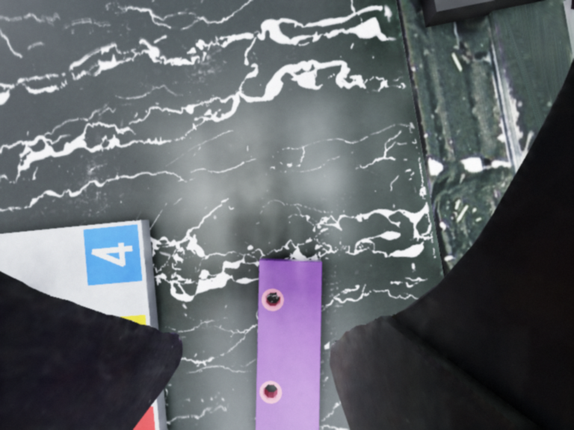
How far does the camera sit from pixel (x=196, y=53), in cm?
About 14.6 cm.
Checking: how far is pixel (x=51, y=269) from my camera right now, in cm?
About 13.9 cm.
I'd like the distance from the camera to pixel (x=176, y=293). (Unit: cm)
About 14.5 cm.
